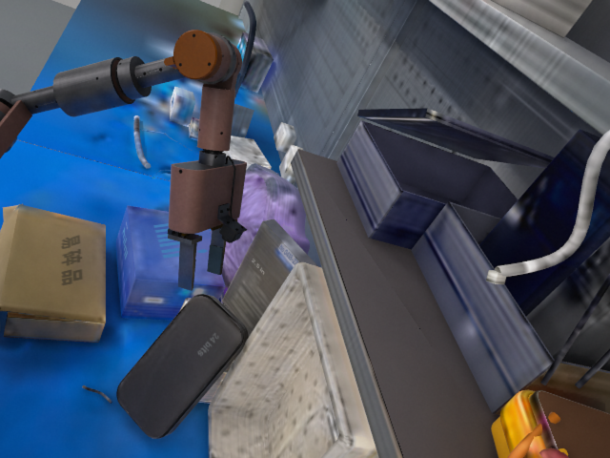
The black zipped tool case at pixel <204, 343> width? No need to be exact. 11 cm
real length of the black zipped tool case at pixel <204, 343>? No need to be exact. 21 cm
what is distance of the bin lid at pixel <449, 133> to the camera
No need to be exact. 51 cm
depth of the bin at pixel <412, 176>
No need to be exact. 65 cm
